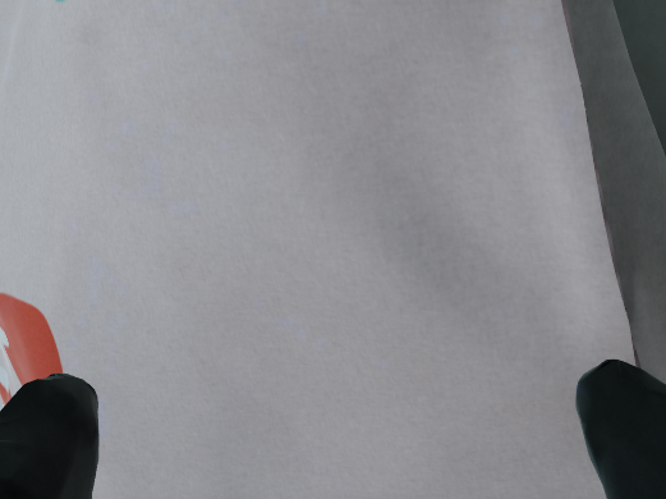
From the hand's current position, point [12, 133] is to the left.
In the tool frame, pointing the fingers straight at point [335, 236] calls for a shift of 7 mm to the right and 28 mm down.
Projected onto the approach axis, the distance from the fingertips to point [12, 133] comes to 175 mm.
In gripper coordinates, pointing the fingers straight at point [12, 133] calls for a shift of 89 mm to the left and 37 mm down.
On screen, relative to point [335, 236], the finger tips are lower.
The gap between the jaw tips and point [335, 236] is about 95 mm.
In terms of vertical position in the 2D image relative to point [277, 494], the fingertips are further up.
